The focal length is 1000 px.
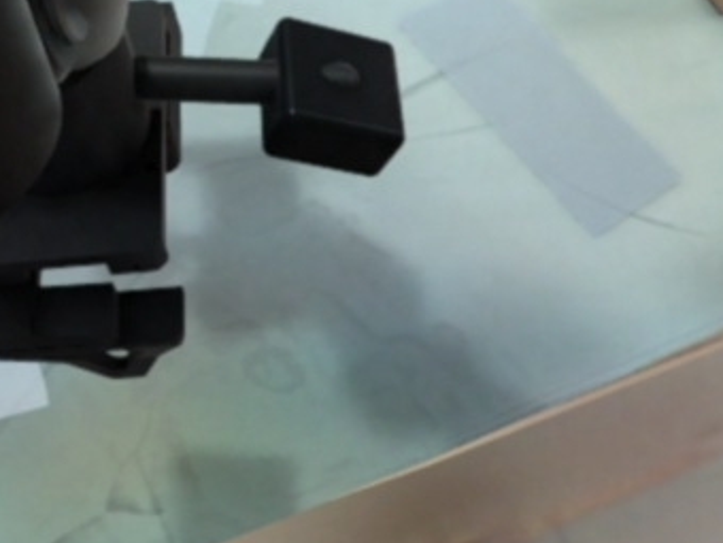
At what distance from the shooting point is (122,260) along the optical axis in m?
0.305

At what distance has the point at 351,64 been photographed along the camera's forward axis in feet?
1.059

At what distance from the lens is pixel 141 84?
0.996 feet

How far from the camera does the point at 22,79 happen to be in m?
0.174

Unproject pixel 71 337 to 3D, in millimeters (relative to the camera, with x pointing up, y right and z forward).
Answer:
(-21, -92, 311)

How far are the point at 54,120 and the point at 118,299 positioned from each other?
14.1 centimetres

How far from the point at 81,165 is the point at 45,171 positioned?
11 millimetres

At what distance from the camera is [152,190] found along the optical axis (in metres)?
0.312

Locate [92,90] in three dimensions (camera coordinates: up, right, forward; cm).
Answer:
(5.1, -7.6, 28.2)

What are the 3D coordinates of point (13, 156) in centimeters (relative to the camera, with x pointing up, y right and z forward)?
(2.1, -6.3, 17.7)

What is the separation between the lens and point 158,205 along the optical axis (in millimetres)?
309

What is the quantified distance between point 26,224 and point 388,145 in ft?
0.380

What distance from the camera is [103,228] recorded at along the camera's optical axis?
0.305 meters

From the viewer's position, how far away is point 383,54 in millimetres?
332

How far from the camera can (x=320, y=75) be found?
31.4 cm

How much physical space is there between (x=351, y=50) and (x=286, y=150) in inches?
1.58
